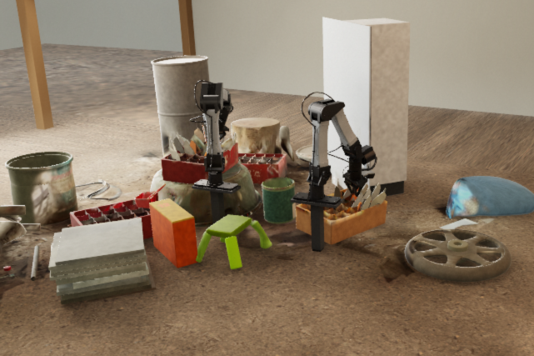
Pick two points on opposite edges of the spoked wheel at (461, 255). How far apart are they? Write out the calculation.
Real span ≈ 42.6 cm
Edge pixels: (404, 255), (511, 255)
Span in the image = 511 − 404 = 107 px
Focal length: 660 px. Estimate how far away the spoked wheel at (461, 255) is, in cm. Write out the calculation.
Distance from the camera = focal length × real span ÷ span in the image = 660 × 42.6 ÷ 107 = 262.8 cm
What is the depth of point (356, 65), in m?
3.188
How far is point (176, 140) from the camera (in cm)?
329.3
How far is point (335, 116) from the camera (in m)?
2.731
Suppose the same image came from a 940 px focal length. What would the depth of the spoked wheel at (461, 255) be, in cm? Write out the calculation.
Distance from the camera = focal length × real span ÷ span in the image = 940 × 42.6 ÷ 107 = 374.2 cm
